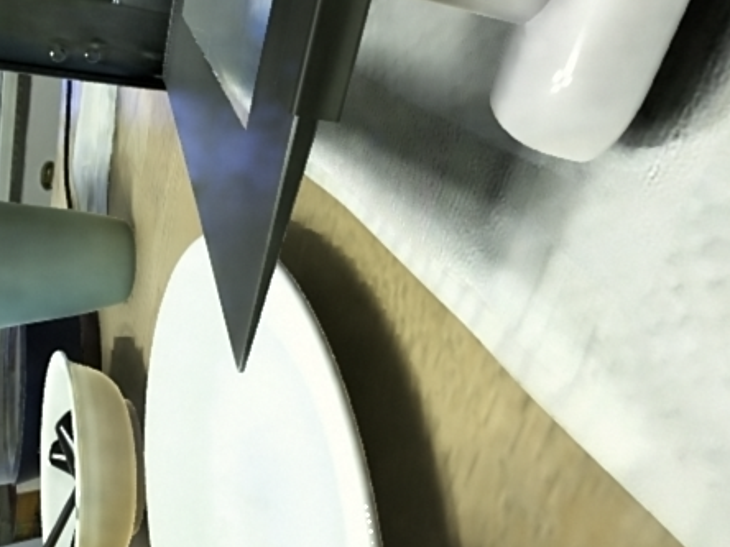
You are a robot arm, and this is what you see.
- From the camera, how far is the surface at [592, 294]?
- The camera is 10.9 cm from the surface at [592, 294].
- Nearer to camera: the surface at [487, 51], or the surface at [364, 150]?
- Looks like the surface at [487, 51].
- Could you estimate how far the surface at [331, 248] is from the camera?
- 18.2 cm, roughly.
- What's the distance from my viewpoint to the surface at [406, 347]?
- The depth is 15.6 cm.
- Give the depth of the surface at [576, 470] relative to the camera.
- About 12.0 cm.
- How far into the scene is the surface at [278, 468], counting from the camera?
- That's 20.1 cm.
